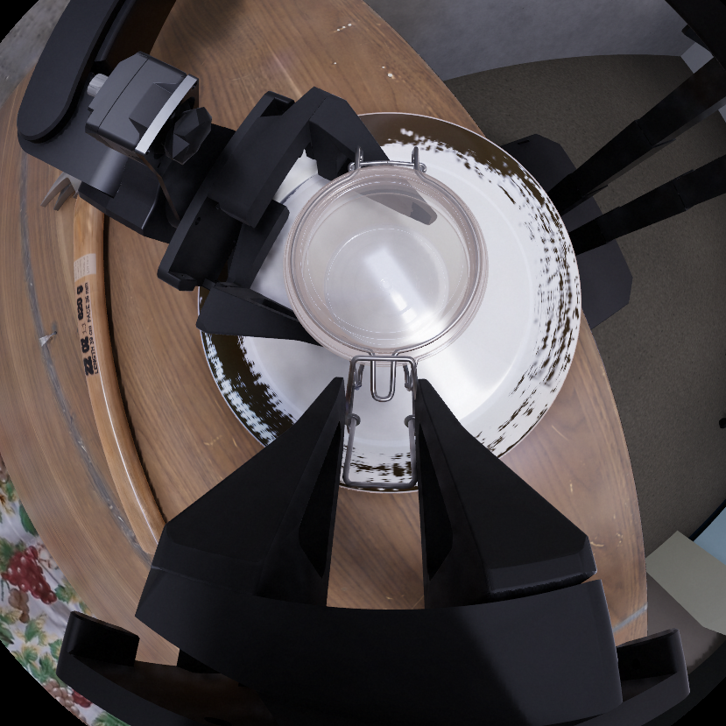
When the hammer at (94, 339) and the clear container at (351, 285) are compared by camera distance, the farther is the hammer.
Of point (243, 268) and point (108, 426), the shallower in depth is point (243, 268).
The distance from the camera to point (425, 501) is nine centimetres.
Point (93, 483) is at a depth of twenty-six centimetres.
In this image, the depth of point (94, 185) is roughly twelve centimetres.
